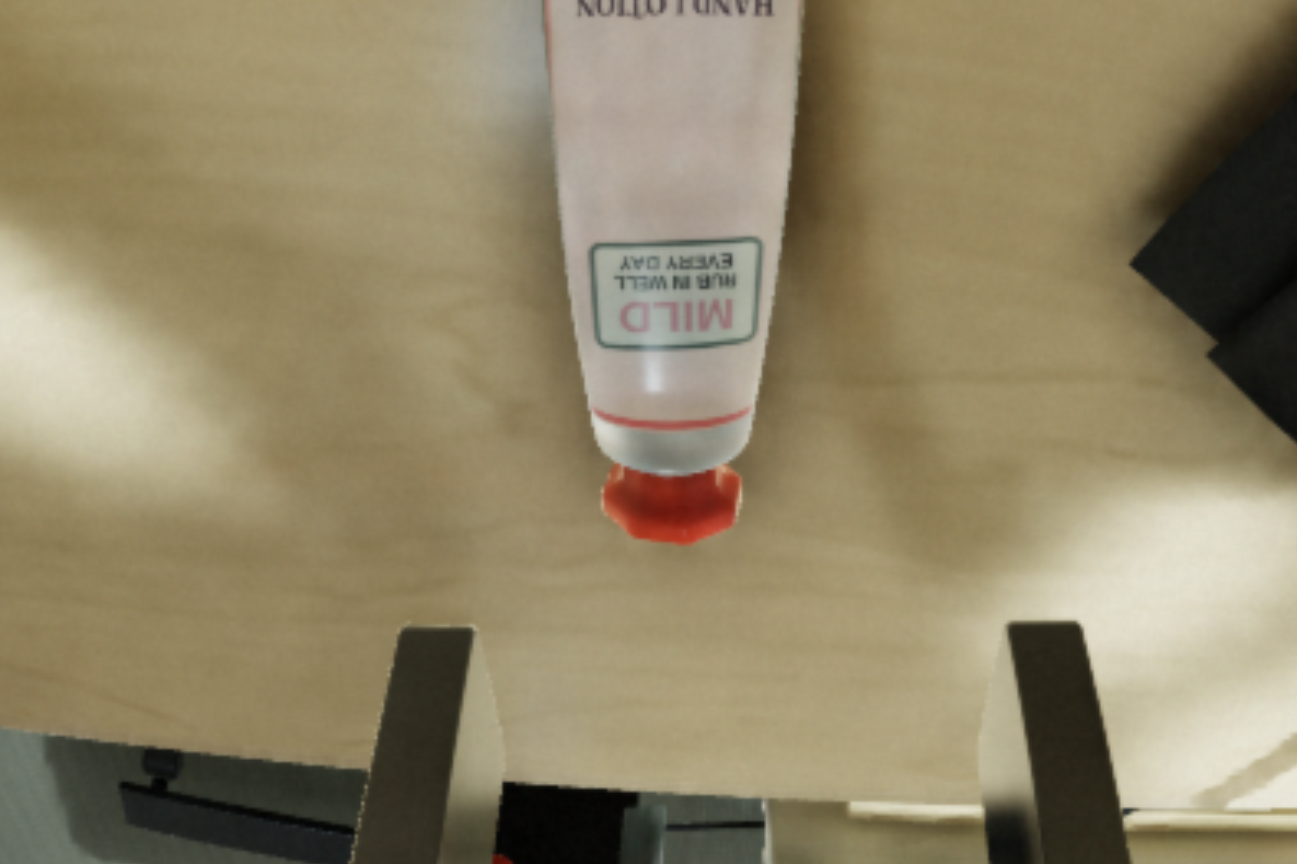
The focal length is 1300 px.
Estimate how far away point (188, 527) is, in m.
0.19
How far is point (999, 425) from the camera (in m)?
0.17
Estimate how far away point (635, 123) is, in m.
0.14
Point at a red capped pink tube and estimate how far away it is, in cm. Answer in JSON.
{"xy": [720, 1], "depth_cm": 13.0}
